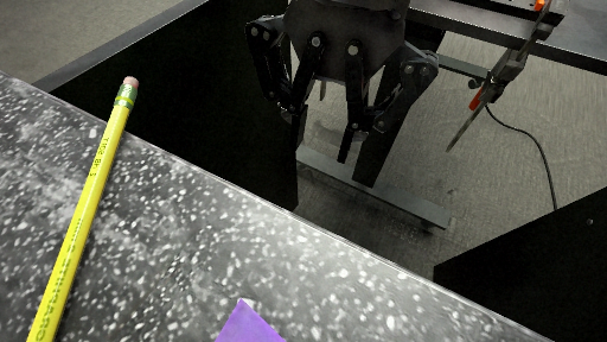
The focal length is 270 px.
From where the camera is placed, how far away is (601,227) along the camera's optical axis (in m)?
0.346

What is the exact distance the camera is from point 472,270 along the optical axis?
615 mm

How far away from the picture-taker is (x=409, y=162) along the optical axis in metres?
1.132

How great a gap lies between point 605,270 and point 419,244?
652 millimetres

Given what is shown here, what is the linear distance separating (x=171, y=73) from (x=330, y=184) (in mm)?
857

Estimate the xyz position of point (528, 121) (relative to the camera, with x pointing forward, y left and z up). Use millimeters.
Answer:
(1231, -1017, 223)

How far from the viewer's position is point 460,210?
3.363 ft

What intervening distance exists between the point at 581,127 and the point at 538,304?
1.252 meters

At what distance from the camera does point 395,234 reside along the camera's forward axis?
983 millimetres

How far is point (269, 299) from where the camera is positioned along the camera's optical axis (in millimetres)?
98

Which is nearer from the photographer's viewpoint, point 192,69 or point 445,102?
point 192,69

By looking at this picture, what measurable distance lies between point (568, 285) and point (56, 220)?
55.1 cm

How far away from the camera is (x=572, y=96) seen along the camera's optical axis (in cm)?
130.3

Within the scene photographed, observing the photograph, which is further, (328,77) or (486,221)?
(486,221)

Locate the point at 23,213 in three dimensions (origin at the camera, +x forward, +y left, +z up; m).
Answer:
(0.116, 0.119, -0.018)

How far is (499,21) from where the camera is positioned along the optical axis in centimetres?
34.8

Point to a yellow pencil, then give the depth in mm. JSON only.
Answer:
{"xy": [80, 221], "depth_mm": 106}

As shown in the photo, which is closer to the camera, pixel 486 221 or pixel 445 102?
pixel 486 221
